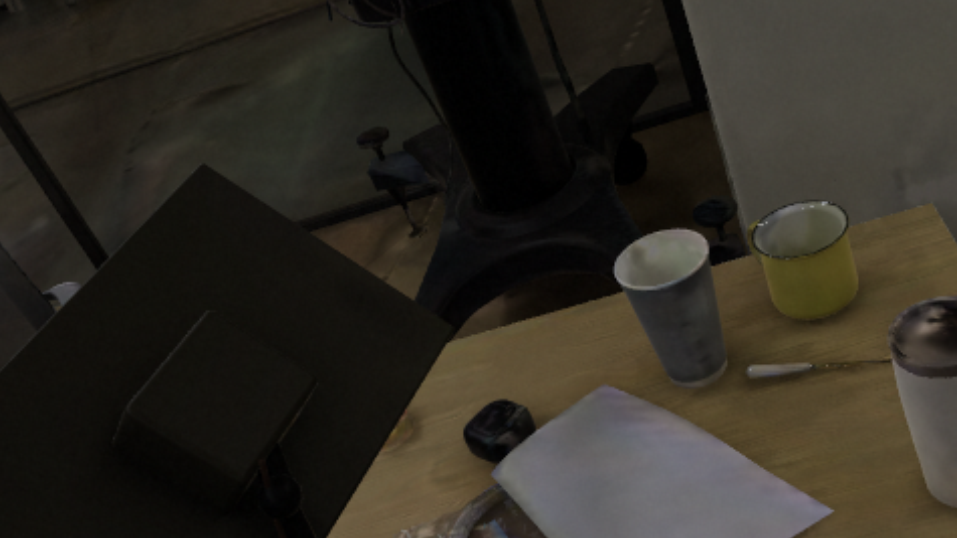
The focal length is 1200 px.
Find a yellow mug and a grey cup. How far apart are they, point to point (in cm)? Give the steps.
Yellow mug: pixel (814, 236), depth ≈ 121.4 cm
Grey cup: pixel (684, 339), depth ≈ 111.6 cm
Offset in the image plane ≈ 17.6 cm
Depth offset = 121.4 - 111.6 = 9.8 cm
Straight-line distance = √(offset in the image plane² + depth offset²) = √(17.6² + 9.8²) = 20.1 cm
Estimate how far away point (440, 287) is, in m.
2.316
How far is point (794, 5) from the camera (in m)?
1.835
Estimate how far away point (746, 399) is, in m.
1.126
